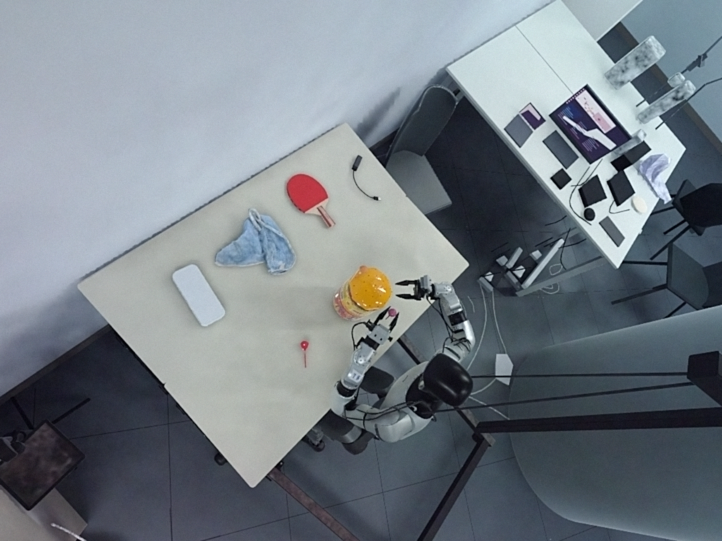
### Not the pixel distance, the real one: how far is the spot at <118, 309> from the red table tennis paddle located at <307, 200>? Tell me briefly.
Just about 76 cm.

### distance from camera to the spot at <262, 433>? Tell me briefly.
Close to 139 cm.

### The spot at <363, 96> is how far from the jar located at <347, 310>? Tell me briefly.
Somewhere around 94 cm.

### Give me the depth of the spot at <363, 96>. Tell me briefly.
Around 189 cm.

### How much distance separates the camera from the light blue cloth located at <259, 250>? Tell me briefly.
Maybe 157 cm.

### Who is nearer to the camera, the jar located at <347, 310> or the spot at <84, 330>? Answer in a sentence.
The jar located at <347, 310> is nearer the lens.

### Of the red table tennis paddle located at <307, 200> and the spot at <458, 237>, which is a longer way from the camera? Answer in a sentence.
My answer is the spot at <458, 237>.

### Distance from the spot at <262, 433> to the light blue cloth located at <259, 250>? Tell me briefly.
~61 cm

